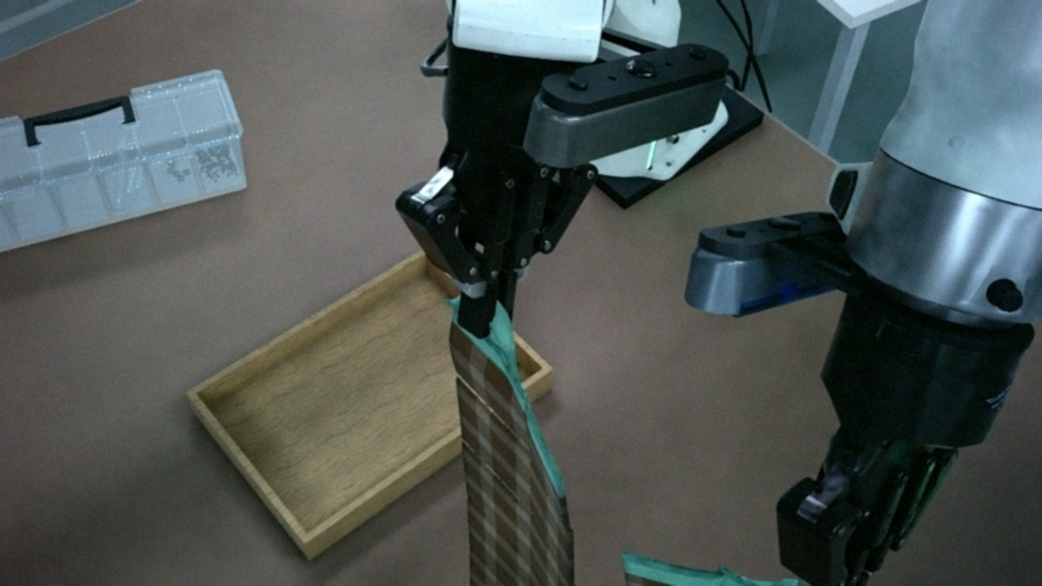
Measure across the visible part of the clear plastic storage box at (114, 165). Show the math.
True size: about 14.6 cm
Endpoints: (99, 101), (128, 218)
Apparent size = sqrt((128 - 99)^2 + (218 - 101)^2) = 121 px
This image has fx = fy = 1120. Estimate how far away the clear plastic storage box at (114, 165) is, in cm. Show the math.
Distance from the camera = focal length * true size / apparent size = 1120 * 14.6 / 121 = 135.1 cm
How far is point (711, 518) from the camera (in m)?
1.164
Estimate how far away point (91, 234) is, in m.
1.386
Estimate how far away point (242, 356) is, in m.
1.278
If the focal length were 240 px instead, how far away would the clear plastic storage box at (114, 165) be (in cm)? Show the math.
Distance from the camera = focal length * true size / apparent size = 240 * 14.6 / 121 = 29.0 cm
